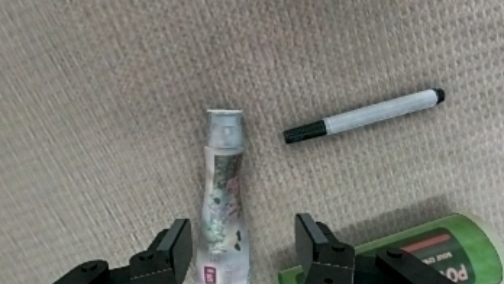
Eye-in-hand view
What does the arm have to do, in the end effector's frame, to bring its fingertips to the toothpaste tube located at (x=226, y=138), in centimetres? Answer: Left: 1.3 cm / up: 4.0 cm / forward: 10.1 cm.
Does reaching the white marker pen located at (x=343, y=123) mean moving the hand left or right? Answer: Right.
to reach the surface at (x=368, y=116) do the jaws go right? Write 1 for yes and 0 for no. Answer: 1
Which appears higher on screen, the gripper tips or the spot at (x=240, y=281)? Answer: The gripper tips.
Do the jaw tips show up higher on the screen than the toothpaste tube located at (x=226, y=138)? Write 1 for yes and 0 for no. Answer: 0.
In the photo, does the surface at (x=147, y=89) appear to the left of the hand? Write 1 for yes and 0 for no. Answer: 1
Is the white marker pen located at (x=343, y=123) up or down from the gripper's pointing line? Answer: Up.
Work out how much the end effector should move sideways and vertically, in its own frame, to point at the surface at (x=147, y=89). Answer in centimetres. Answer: Left: 8.7 cm / up: 8.1 cm.
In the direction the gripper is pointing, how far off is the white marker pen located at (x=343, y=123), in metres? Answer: About 0.121 m.
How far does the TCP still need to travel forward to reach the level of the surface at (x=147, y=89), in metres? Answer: About 0.139 m.
